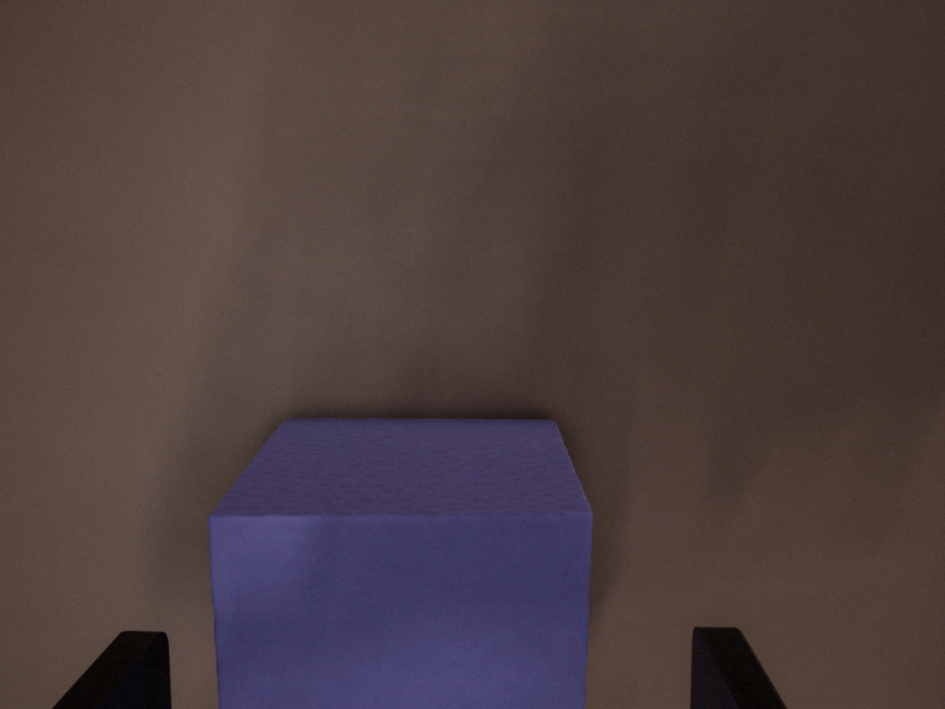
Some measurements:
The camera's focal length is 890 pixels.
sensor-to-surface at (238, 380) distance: 194 mm
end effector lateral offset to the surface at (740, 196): 62 mm to the right
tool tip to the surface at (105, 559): 88 mm
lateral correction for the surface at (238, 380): Left
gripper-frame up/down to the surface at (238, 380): 43 mm up
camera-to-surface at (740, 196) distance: 188 mm
